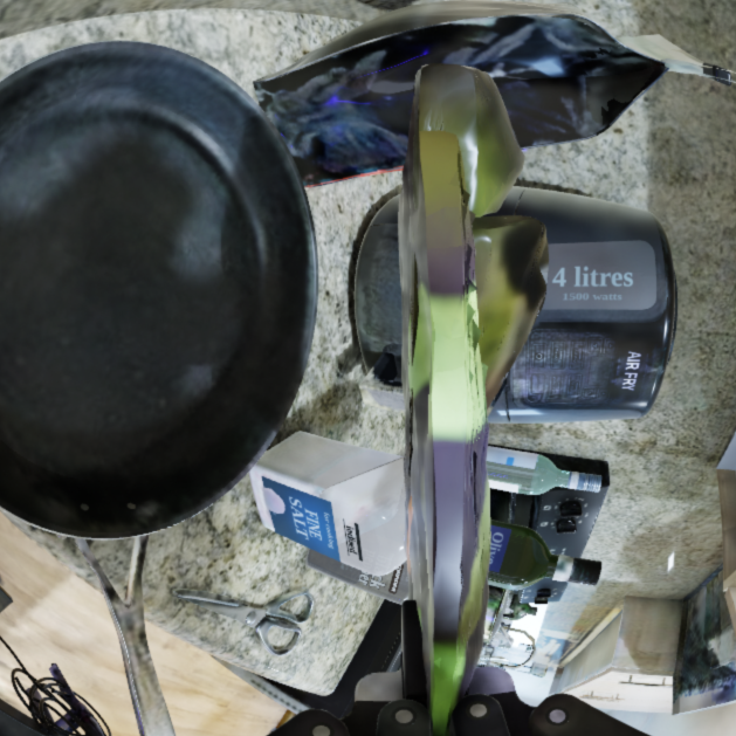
The spot at (308, 412) is more remote from the camera than the black frying pan at pixel (67, 280) by 212mm.
The segment joining the black frying pan at pixel (67, 280) and the light green bottle at pixel (535, 473) has a length of 651mm.
The distance from the camera to the light green bottle at pixel (535, 473) exceeds that to the spot at (344, 198) by 213mm.
Of the spot at (63, 612) and the spot at (165, 492), the shallower in depth is the spot at (165, 492).
In camera coordinates, the spot at (42, 595) has a depth of 775mm.
The front-to-back separation from the spot at (150, 90) back to the spot at (676, 440) is 424mm.
The vector from the spot at (676, 440) to the spot at (344, 198) has a length of 729mm.
Taking depth into account, the spot at (165, 492) and the spot at (150, 90) are 243mm apart.
